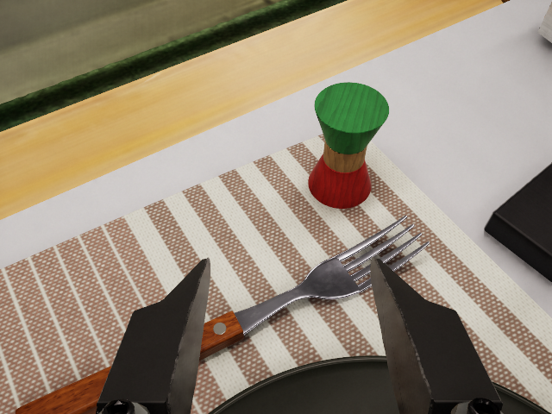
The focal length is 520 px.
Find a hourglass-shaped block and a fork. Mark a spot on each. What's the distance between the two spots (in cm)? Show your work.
Hourglass-shaped block: at (362, 105), depth: about 24.9 cm
Fork: at (215, 340), depth: about 22.8 cm
Difference in the image plane: about 12.7 cm
Depth difference = 24.9 - 22.8 = 2.1 cm
Straight-line distance = sqrt(difference in the image plane^2 + depth difference^2) = sqrt(12.7^2 + 2.1^2) = 12.9 cm
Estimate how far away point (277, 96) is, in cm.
37.4
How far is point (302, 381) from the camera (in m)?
0.206
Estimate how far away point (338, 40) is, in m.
0.414
